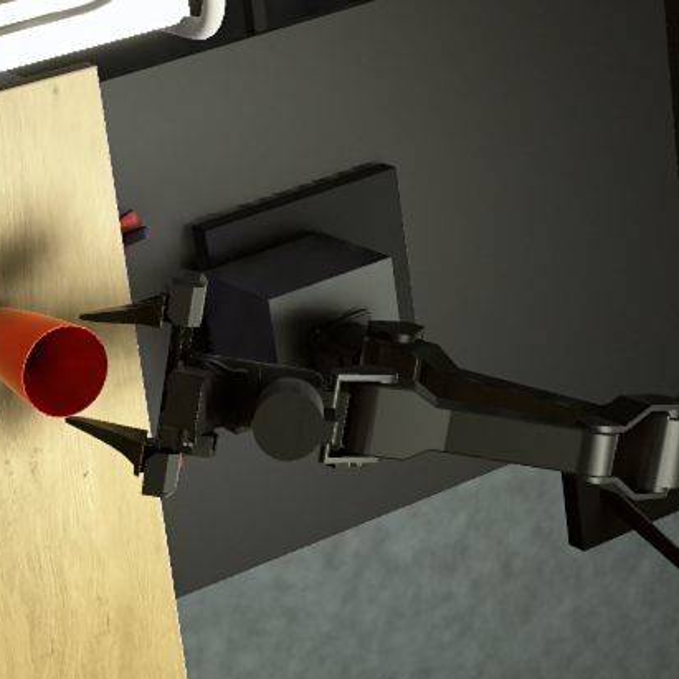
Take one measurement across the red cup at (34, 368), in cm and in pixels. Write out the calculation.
Actual size: about 7.4 cm
Edges: (24, 399), (52, 317)
Apparent size = sqrt((52 - 24)^2 + (399 - 317)^2) = 87 px
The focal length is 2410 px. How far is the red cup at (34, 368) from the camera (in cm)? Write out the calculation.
Distance = focal length * actual size / apparent size = 2410 * 7.4 / 87 = 205.0 cm
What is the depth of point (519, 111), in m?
2.526
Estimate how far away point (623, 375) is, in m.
2.693
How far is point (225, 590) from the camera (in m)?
3.440
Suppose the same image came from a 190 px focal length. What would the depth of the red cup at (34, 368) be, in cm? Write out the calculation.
Distance = focal length * actual size / apparent size = 190 * 7.4 / 87 = 16.2 cm
